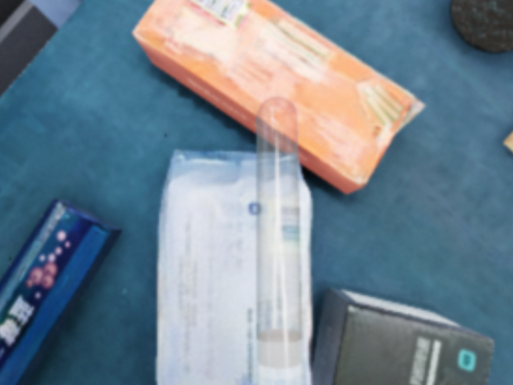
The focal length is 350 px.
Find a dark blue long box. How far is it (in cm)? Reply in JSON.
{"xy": [73, 255], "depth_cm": 28.3}
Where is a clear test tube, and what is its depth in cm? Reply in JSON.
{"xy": [287, 370], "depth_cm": 13.9}
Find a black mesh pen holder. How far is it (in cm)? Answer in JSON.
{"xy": [495, 17], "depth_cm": 29.2}
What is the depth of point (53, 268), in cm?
28.2
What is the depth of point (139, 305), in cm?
30.2
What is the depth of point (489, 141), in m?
0.323
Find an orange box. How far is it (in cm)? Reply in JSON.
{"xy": [328, 92], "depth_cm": 27.3}
